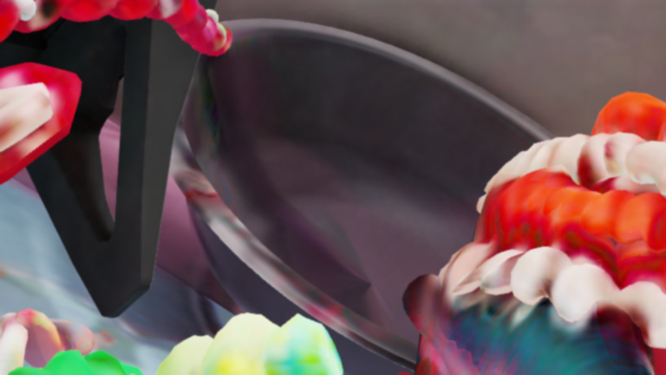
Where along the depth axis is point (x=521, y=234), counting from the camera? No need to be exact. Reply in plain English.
Its depth is about 27 cm.
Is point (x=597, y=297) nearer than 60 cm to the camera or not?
yes
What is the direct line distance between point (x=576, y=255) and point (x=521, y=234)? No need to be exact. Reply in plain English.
Roughly 2 cm.
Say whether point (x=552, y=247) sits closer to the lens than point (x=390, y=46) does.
yes
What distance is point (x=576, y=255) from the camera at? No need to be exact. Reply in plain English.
Maybe 25 cm.
